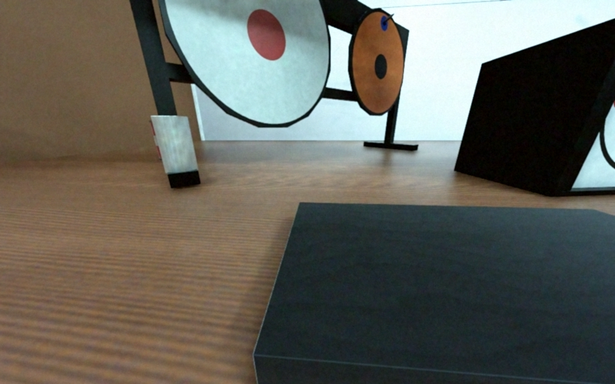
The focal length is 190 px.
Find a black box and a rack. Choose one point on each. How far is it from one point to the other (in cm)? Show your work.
Black box: pixel (523, 116), depth ≈ 13.4 cm
Rack: pixel (166, 125), depth ≈ 13.0 cm
Difference in the image plane ≈ 25.5 cm
Depth difference = 13.4 - 13.0 = 0.4 cm
Total distance = √(difference in the image plane² + depth difference²) = √(25.5² + 0.4²) = 25.5 cm
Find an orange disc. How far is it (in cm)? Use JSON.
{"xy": [378, 92], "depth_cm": 29.6}
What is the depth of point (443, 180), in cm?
16.0
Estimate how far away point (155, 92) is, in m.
0.155
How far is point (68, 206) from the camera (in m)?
0.112
